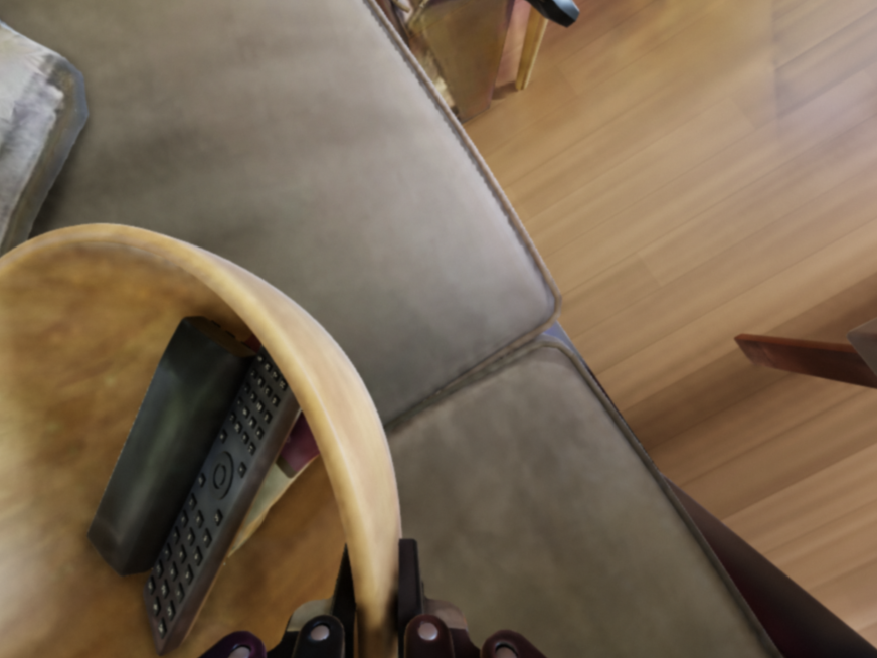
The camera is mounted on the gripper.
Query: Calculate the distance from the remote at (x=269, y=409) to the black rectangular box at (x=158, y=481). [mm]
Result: 84
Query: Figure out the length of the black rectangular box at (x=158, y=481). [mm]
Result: 161
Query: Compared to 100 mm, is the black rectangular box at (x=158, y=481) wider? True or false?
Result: False
